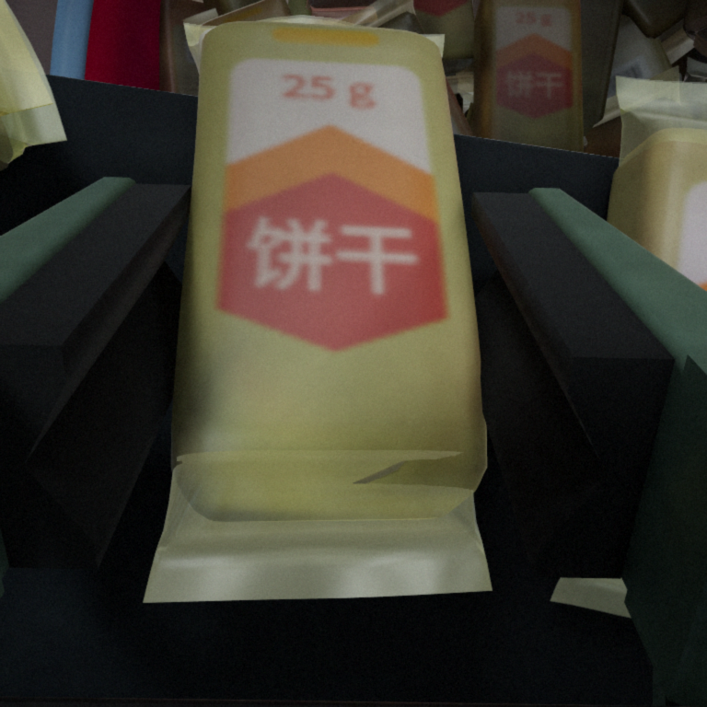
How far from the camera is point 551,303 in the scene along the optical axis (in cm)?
6.3

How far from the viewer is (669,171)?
0.108 metres

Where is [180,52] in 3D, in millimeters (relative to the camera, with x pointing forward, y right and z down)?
(298, -70, -122)

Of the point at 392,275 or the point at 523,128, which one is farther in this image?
the point at 523,128

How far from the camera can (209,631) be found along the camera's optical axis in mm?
131

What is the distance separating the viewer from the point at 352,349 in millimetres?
87

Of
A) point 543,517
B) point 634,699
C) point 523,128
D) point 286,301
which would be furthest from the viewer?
point 523,128

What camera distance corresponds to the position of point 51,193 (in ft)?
0.435

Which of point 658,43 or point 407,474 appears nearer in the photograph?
point 407,474

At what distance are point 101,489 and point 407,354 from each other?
38 mm

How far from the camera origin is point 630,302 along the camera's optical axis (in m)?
0.063

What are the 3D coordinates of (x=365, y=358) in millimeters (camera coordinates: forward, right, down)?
(86, 1, 1)

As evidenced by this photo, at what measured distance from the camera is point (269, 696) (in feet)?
0.431

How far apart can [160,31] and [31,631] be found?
24.6 centimetres

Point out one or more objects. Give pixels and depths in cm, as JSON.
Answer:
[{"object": "loose yellow packet", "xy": [319, 253], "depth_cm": 9.1}]

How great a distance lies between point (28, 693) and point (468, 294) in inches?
4.22

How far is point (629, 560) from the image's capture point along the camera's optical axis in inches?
2.42

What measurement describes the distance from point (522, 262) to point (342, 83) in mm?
44
